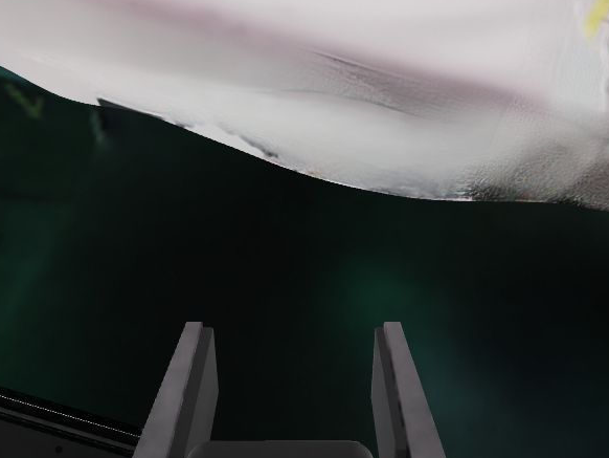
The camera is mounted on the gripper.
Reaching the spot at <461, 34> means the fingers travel 3.9 inches right, 1.7 inches up and 9.6 inches forward.
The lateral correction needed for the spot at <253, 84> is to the left.
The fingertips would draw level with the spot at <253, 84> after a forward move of 11.1 inches.
